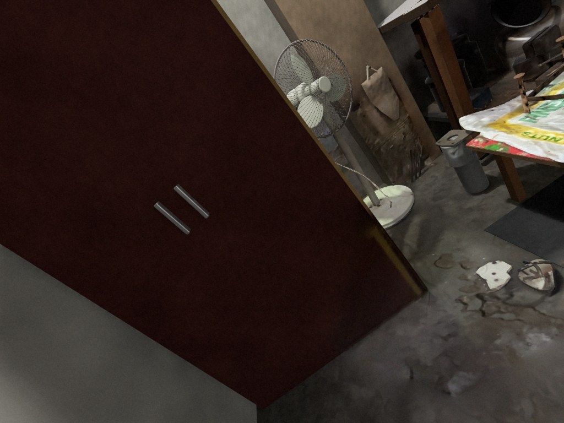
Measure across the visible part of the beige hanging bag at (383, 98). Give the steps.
Actual span ≈ 34.5 cm
Endpoints: (366, 66), (395, 120)
Span in the image = √((395 − 366)² + (120 − 66)²) = 61 px
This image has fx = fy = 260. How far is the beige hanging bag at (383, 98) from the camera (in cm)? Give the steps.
Depth = focal length × actual span / span in the image = 260 × 34.5 / 61 = 147.0 cm
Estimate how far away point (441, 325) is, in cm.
96.0
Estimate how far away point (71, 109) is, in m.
0.662
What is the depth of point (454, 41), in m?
1.462
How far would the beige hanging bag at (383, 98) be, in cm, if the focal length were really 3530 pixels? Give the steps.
Depth = focal length × actual span / span in the image = 3530 × 34.5 / 61 = 1996.5 cm
